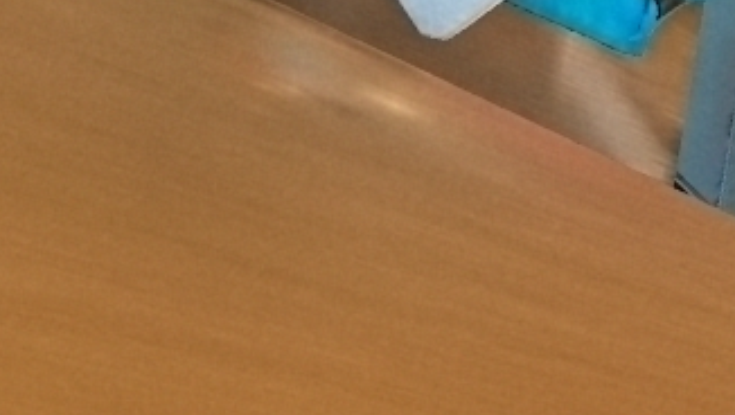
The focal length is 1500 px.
What is the distance between the camera and the surface at (x=170, y=1), in m? Round it. Tell me briefly.
Answer: The surface at (x=170, y=1) sits 0.57 meters from the camera.
What is the distance between the camera and the surface at (x=591, y=111), in m? Round it. Answer in a sentence.
Answer: The distance between the camera and the surface at (x=591, y=111) comes out to 0.87 meters.
I want to know how far the surface at (x=149, y=368) is from the camera. Use m. Round it. Answer in a sentence.
Answer: From where the picture was taken, the surface at (x=149, y=368) is about 0.56 meters away.
The surface at (x=623, y=361) closer than the surface at (x=84, y=226)?
Answer: No
